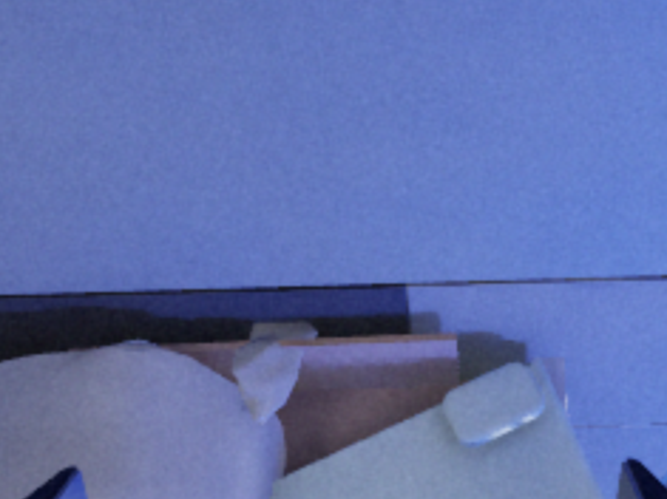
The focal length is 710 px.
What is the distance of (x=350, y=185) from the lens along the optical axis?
0.689 feet

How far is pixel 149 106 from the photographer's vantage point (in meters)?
0.19

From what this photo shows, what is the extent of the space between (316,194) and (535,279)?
0.299 ft

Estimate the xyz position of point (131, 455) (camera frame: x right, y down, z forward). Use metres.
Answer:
(-0.066, 0.068, 0.258)

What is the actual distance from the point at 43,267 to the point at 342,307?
0.10 m

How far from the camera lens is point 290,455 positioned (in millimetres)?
308

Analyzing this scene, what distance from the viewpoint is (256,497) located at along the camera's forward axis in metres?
0.27

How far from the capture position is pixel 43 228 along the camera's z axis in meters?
0.24

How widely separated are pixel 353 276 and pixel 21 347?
0.15 metres

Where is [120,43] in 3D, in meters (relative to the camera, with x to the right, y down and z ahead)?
(-0.048, -0.048, 0.170)

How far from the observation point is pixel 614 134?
0.18 m

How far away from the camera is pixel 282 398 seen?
272mm

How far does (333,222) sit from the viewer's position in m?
0.23

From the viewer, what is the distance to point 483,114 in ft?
0.59

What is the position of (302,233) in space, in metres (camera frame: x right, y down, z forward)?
(-0.009, -0.006, 0.233)
